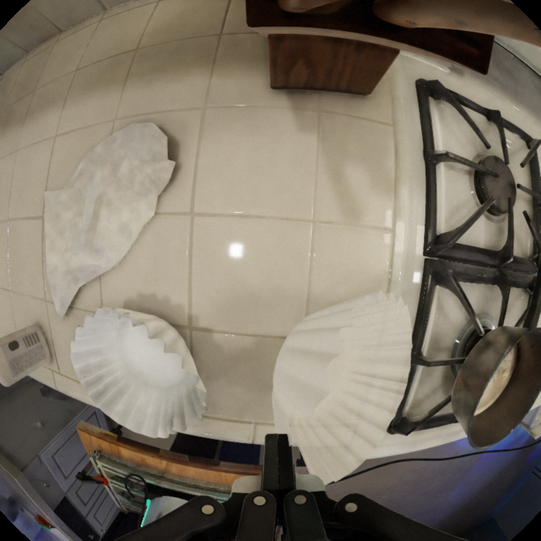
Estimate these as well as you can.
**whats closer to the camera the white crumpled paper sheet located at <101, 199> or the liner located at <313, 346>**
the liner

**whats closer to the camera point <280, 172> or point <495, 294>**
point <280, 172>

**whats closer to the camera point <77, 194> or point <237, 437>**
point <77, 194>

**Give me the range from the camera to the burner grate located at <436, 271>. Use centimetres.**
~22.1 centimetres

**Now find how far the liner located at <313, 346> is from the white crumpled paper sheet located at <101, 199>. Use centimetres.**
~24.5 centimetres

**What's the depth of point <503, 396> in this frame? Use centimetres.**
~20.8 centimetres

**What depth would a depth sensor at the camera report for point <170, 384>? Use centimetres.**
~23.9 centimetres

